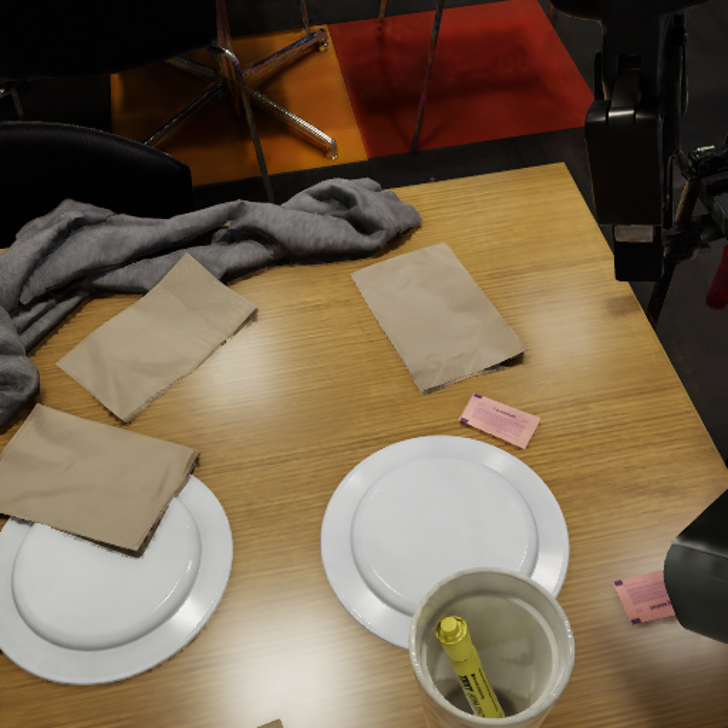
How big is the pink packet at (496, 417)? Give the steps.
Real size ≈ 6.0 cm
Edges: (468, 405), (533, 434)
Size in the image = √((533 - 468)² + (434 - 405)²) = 71 px
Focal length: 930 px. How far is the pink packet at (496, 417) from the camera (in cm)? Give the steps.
Distance = focal length · real size / size in the image = 930 · 6.0 / 71 = 78.6 cm
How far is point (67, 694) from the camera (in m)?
0.643
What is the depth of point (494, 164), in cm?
221.8
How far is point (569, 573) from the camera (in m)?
0.687
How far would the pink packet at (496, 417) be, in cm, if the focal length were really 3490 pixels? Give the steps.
Distance = focal length · real size / size in the image = 3490 · 6.0 / 71 = 294.9 cm
